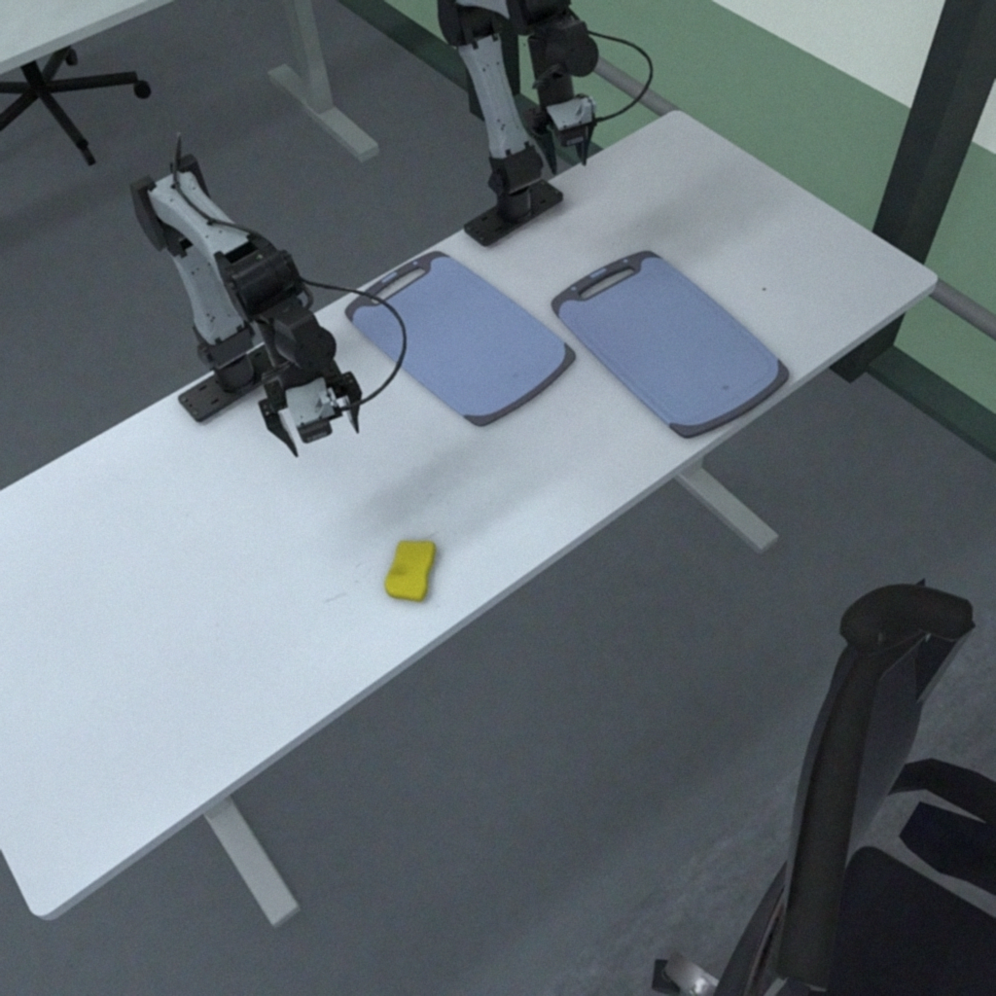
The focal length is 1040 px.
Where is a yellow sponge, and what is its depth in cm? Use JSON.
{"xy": [412, 576], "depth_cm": 151.7}
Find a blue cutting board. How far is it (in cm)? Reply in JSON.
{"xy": [674, 349], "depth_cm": 174.0}
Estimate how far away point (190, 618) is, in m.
1.523
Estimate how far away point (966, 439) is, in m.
2.542
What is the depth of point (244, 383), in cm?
174.1
